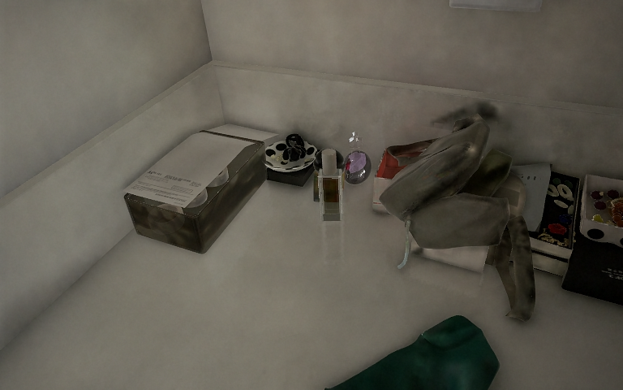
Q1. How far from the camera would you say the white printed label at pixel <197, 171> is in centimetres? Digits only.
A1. 69.9

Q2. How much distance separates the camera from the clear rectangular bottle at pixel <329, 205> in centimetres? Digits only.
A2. 68.5

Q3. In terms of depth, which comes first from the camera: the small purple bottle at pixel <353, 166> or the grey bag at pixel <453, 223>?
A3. grey bag

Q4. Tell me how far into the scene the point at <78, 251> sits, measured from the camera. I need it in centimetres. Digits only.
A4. 63.1

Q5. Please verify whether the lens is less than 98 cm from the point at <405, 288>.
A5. yes

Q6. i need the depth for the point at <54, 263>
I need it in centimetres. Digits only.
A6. 60.0

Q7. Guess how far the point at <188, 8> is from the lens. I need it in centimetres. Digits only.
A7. 76.4

